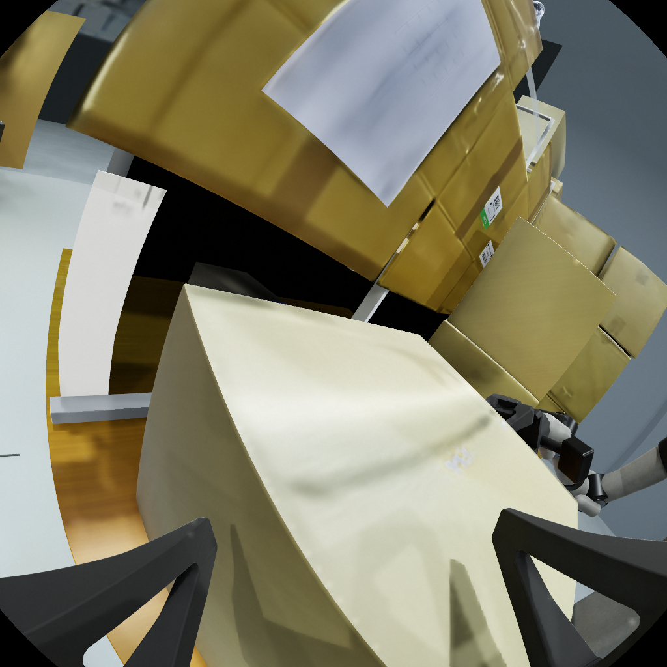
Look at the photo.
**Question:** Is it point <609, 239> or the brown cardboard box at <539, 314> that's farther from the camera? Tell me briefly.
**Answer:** point <609, 239>

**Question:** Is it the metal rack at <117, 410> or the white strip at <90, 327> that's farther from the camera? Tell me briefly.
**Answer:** the metal rack

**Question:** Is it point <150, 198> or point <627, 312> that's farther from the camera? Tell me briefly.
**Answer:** point <627, 312>

